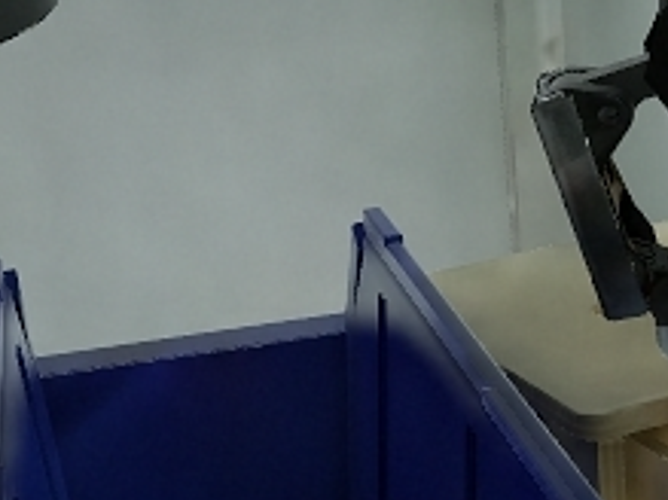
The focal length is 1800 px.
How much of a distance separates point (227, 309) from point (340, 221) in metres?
0.108

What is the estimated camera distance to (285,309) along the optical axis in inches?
54.06

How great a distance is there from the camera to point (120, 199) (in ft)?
4.293

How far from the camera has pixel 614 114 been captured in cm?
44.3

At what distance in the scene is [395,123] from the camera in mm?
1368

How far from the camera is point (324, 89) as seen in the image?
1.342 metres

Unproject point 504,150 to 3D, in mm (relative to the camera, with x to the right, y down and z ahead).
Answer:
(134, -78, 1406)

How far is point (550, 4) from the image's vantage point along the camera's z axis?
4.541 feet

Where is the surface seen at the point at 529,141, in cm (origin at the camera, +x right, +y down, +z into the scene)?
(15.3, -8.5, 140.6)

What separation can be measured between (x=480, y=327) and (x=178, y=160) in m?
0.769

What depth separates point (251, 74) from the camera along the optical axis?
1.320 m

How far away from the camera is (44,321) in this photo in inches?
51.61

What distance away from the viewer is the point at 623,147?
1.443 metres

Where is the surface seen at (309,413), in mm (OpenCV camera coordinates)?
(-9, 59, 663)
